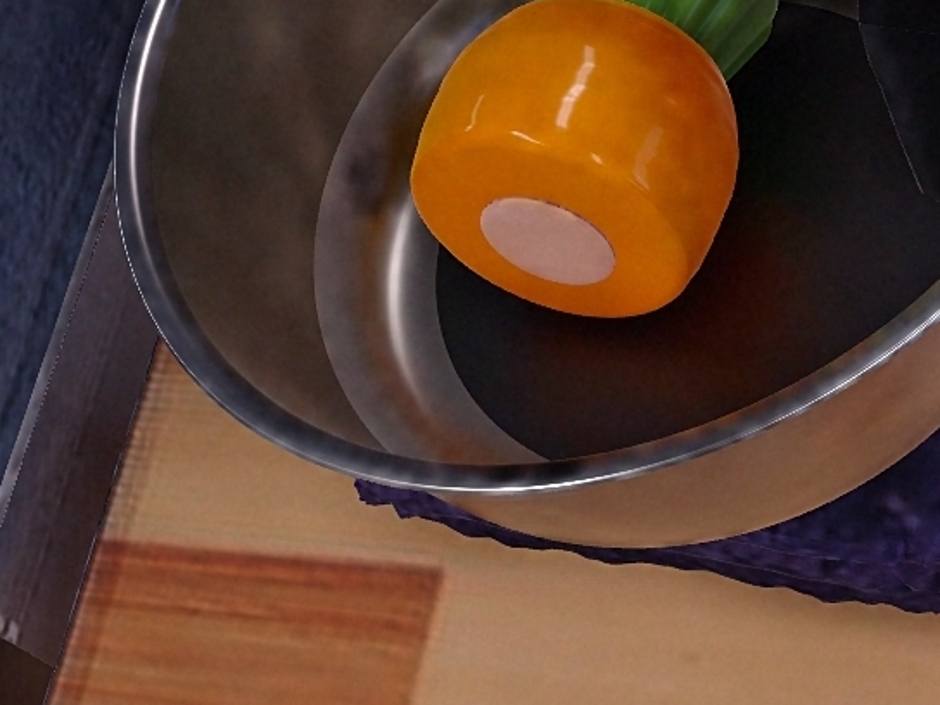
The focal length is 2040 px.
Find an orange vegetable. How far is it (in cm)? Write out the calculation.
Location: (522, 137)
Edges: (438, 93), (737, 165)
Span in pixels = √((737 - 438)² + (165 - 93)²) = 308 px
True span ≈ 3.6 cm
Depth = focal length × true span / span in pixels = 2040 × 3.6 / 308 = 23.8 cm
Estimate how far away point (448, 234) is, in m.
0.25
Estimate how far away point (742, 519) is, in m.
0.23
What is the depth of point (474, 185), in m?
0.24
